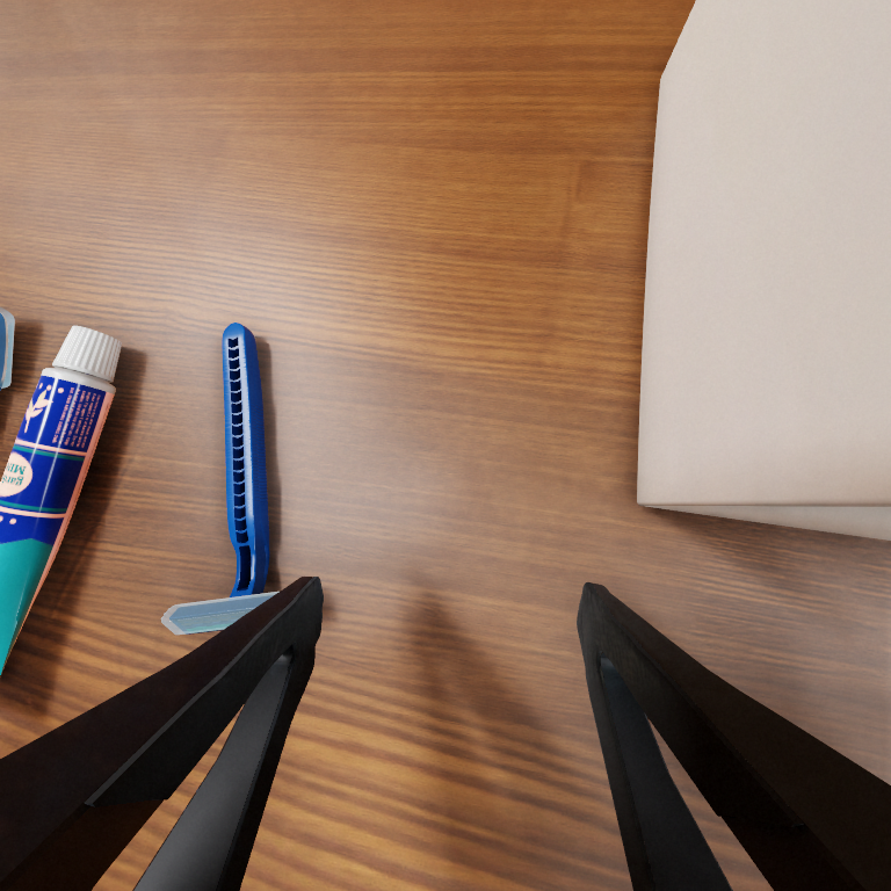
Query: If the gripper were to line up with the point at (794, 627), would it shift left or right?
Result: right
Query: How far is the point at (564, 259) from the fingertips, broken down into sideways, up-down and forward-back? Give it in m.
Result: 0.045 right / 0.084 up / 0.100 forward
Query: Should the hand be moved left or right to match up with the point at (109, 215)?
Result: left
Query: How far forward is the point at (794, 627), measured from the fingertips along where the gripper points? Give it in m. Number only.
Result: 0.021
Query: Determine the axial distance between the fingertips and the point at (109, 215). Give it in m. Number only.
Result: 0.126
